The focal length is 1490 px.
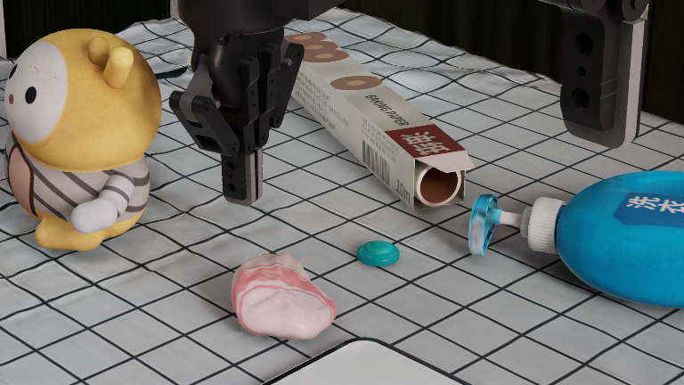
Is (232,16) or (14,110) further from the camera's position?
(14,110)

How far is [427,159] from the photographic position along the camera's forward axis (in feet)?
3.493

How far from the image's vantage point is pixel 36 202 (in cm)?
100.7

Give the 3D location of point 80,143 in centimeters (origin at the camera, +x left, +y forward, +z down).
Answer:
(16.9, 96.0, -3.1)

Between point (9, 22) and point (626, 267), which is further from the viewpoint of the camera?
point (9, 22)

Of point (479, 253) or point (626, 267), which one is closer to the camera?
point (626, 267)

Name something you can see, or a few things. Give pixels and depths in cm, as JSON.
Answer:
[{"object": "yellow plush toy", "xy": [68, 148], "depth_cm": 96.2}, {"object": "long baking paper box", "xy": [394, 143], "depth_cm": 109.6}, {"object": "small teal disc", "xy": [383, 250], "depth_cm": 100.6}]

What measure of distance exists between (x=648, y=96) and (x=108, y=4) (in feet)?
2.612

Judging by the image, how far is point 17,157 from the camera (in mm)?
1009

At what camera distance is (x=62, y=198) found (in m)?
0.991

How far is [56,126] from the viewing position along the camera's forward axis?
95.5 cm

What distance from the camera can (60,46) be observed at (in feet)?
3.177

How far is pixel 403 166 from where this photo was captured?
1.087 meters

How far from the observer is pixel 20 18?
216.3 centimetres

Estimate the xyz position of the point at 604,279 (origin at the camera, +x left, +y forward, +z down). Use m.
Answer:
(-0.166, 0.943, 0.055)

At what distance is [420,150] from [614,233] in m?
0.192

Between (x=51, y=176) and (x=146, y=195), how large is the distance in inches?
2.58

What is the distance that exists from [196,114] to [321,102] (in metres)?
0.334
